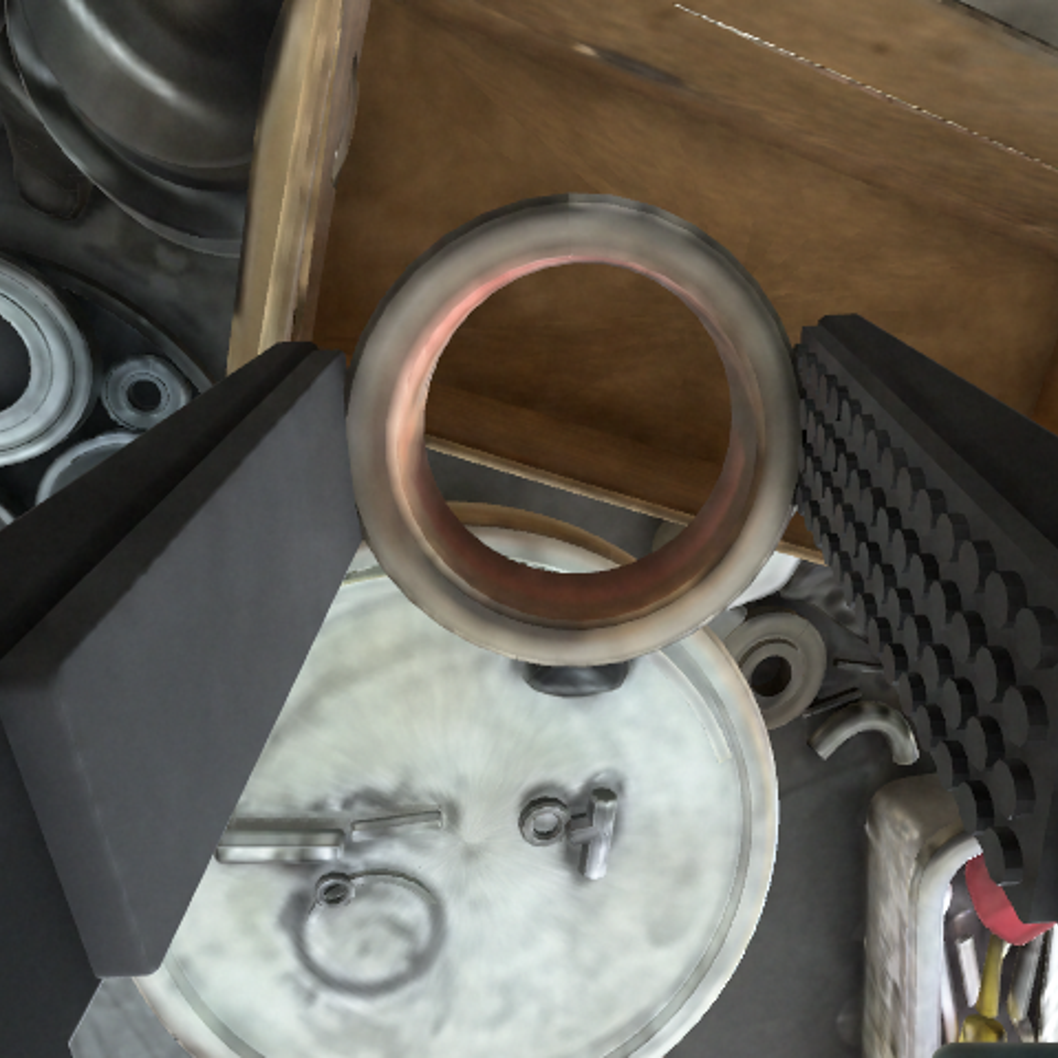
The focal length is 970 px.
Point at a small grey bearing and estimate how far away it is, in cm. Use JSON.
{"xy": [164, 378], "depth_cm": 22.2}
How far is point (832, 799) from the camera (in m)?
0.31
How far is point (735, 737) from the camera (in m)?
0.17
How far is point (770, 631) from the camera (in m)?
0.28
